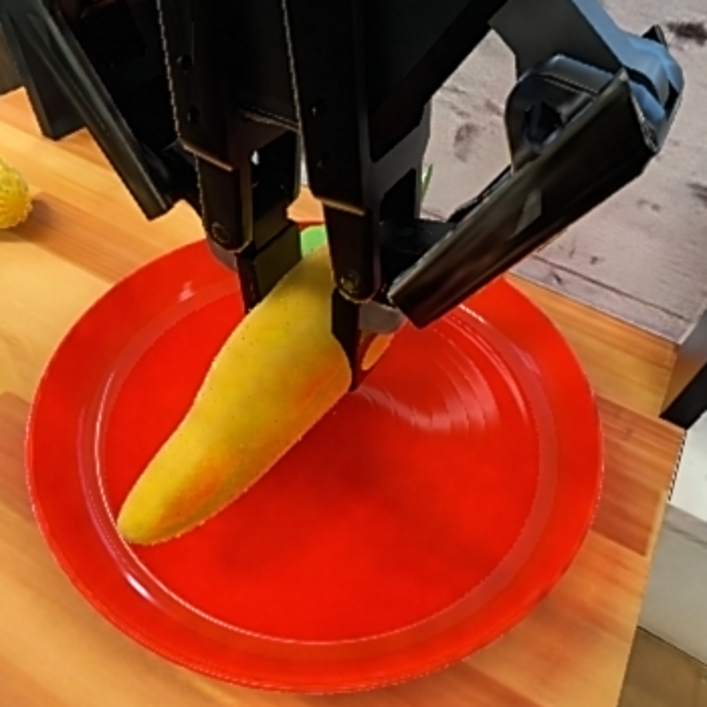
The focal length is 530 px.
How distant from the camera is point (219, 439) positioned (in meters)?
0.13

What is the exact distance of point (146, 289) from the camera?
21.3cm

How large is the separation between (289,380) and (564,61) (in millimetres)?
90

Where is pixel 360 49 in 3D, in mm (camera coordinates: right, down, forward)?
(2, -46, 91)

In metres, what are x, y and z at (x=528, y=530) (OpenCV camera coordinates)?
(0.058, 0.060, 0.160)

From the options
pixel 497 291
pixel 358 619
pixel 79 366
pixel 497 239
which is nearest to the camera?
pixel 497 239

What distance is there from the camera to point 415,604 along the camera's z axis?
0.14 meters

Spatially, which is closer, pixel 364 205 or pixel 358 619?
pixel 364 205

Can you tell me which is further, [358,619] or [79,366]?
[79,366]

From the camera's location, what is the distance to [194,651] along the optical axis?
12.6 centimetres

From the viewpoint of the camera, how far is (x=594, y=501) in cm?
14.9

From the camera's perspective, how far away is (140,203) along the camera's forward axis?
142mm

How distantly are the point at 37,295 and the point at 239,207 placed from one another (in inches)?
5.57

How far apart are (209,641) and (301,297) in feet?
0.31

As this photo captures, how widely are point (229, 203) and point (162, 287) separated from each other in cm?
9.8

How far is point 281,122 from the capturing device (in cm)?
11.3

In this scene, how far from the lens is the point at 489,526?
162 mm
